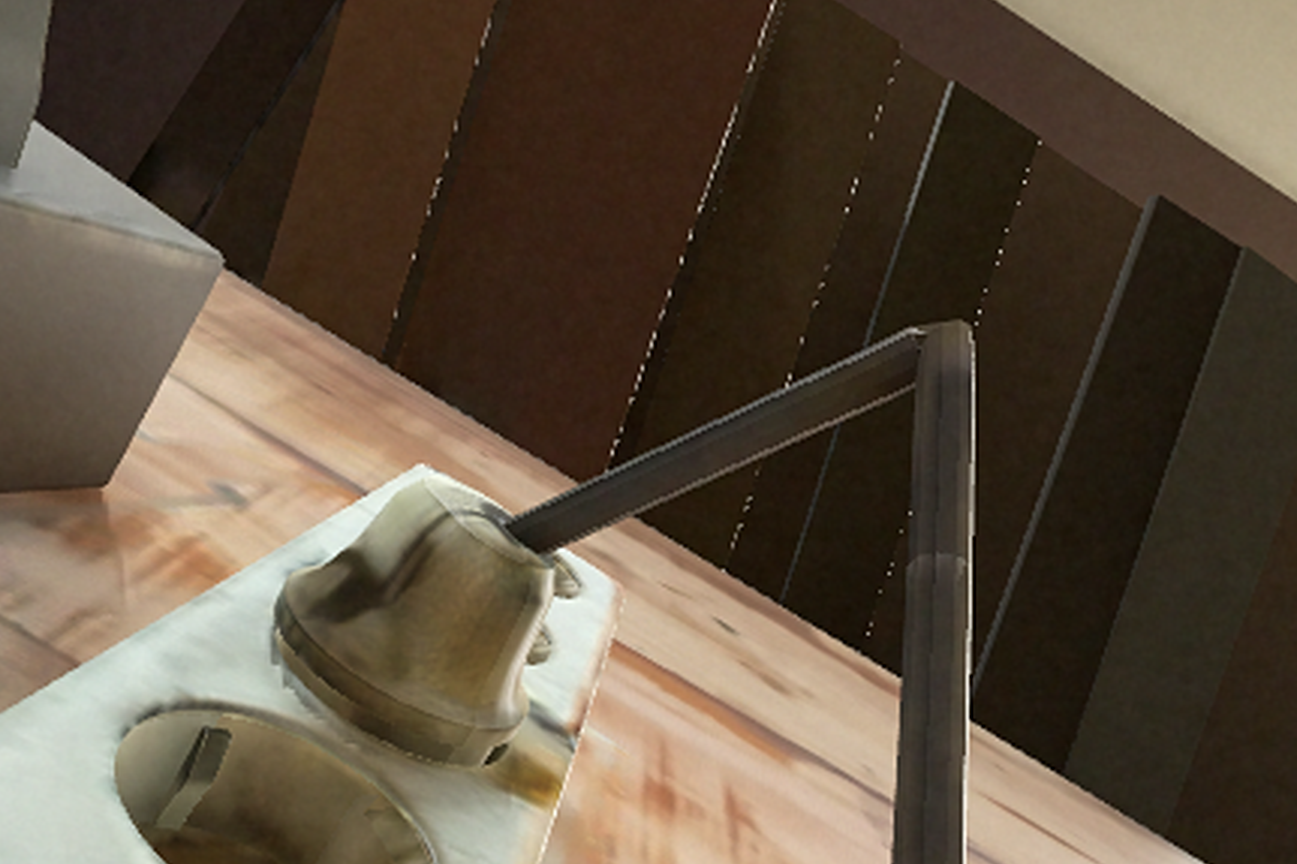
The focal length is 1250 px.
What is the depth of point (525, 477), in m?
0.56
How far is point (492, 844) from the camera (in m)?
0.15
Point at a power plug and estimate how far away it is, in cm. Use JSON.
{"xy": [386, 657], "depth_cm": 16.3}
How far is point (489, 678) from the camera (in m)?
0.17
